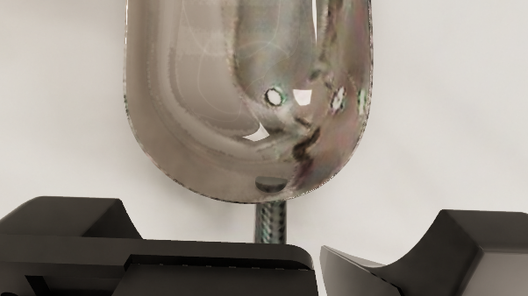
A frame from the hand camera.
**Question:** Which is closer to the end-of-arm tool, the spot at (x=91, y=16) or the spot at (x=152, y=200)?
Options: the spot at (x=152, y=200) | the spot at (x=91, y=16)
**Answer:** the spot at (x=152, y=200)

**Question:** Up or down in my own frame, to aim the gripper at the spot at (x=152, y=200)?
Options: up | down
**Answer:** up

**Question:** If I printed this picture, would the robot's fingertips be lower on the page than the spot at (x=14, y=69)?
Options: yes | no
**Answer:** yes

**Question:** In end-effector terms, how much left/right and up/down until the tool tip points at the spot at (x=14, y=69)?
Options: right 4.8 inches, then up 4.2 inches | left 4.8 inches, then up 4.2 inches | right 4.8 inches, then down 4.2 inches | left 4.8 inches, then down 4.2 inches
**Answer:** left 4.8 inches, then up 4.2 inches

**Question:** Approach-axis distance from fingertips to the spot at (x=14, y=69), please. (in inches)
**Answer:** 0.3 inches

